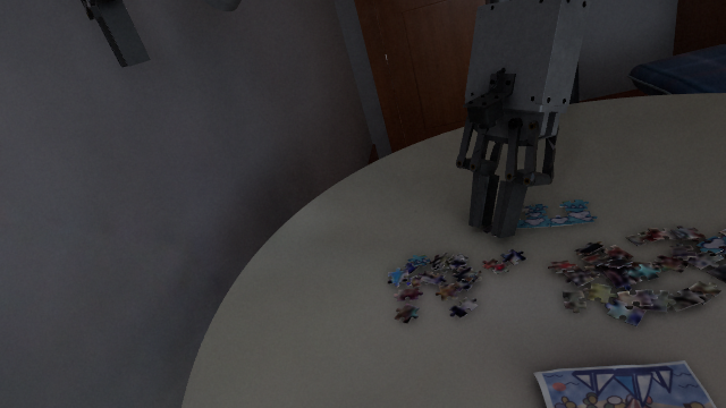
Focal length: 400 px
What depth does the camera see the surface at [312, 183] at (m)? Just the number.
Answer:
1.363
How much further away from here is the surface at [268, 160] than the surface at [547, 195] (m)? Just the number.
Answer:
0.604
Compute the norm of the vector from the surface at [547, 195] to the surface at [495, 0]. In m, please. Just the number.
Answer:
0.415
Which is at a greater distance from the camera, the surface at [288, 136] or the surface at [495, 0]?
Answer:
surface at [288, 136]
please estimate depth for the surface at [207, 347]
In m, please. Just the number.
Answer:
0.389
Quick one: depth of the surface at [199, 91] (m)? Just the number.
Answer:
0.812
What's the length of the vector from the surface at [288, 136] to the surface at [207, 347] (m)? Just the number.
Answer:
0.911
